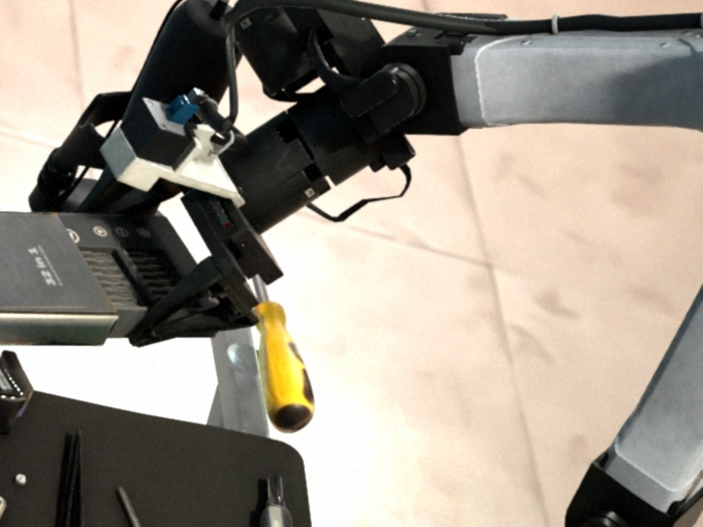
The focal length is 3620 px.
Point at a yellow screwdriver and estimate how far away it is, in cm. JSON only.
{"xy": [280, 386], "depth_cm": 234.8}
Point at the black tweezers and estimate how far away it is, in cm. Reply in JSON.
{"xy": [72, 474], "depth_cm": 223.4}
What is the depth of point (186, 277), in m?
2.203
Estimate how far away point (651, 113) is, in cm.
209.9
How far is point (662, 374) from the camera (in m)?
2.154
